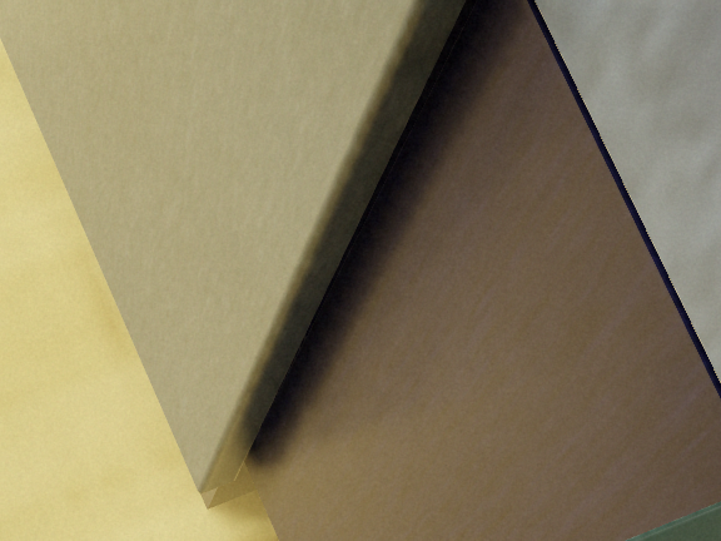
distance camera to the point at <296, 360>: 113.0 cm
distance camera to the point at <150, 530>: 136.9 cm
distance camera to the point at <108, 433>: 138.0 cm
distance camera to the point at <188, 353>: 119.0 cm
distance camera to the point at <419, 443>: 100.8 cm
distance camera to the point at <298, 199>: 94.6 cm
